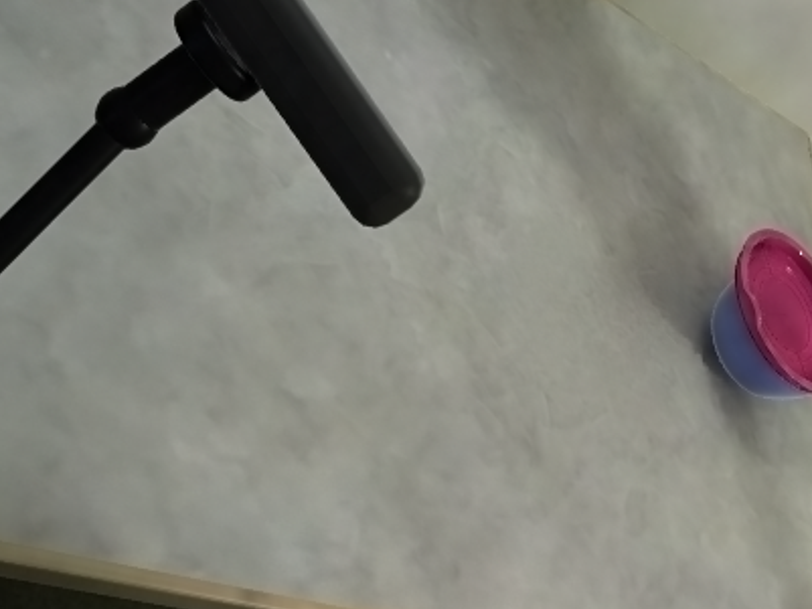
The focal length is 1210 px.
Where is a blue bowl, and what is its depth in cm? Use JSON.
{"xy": [738, 349], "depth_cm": 119.9}
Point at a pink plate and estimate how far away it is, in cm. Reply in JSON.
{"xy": [784, 288], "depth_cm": 124.9}
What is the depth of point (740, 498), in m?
1.20
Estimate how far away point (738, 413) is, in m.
1.25
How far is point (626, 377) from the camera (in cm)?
113.7
